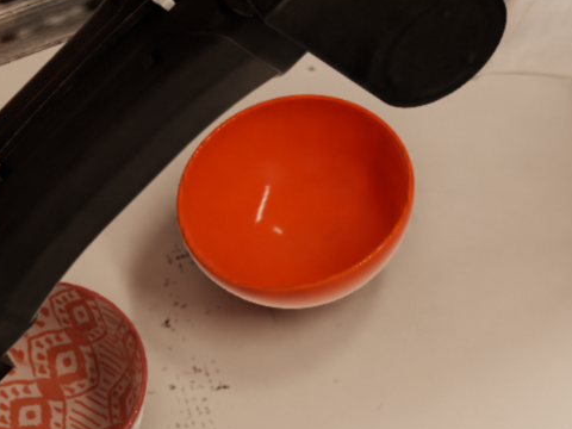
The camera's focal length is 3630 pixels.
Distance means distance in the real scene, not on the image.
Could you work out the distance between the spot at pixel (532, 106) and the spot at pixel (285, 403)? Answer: Somewhere around 0.20 m.
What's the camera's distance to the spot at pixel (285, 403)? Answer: It's 1.71 m away.
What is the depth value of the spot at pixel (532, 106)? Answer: 1.78 m from the camera.
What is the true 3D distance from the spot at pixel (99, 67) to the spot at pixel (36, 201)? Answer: Close to 0.06 m.
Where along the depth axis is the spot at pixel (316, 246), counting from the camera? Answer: 1.75 m or so.
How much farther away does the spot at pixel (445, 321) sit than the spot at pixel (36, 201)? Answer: Around 0.32 m, I think.
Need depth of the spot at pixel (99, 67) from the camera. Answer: 1.40 m, roughly.
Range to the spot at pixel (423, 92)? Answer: Around 1.44 m.
